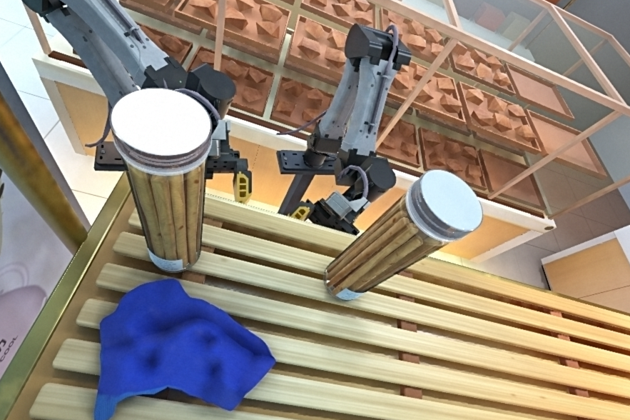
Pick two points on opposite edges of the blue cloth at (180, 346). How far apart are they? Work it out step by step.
Physical size ≈ 10.2 cm
Edges: (174, 279), (185, 392)
Size in pixels = √((185 − 174)² + (392 − 279)²) = 114 px
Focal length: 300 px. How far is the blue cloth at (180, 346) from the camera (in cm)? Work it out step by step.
Distance from the camera = focal length × physical size ÷ size in pixels = 300 × 10.2 ÷ 114 = 26.8 cm
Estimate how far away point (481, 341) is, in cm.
43.7
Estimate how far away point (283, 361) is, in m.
0.323
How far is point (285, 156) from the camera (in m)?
0.895
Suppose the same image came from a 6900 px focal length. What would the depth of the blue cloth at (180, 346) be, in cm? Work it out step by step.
Distance from the camera = focal length × physical size ÷ size in pixels = 6900 × 10.2 ÷ 114 = 617.4 cm
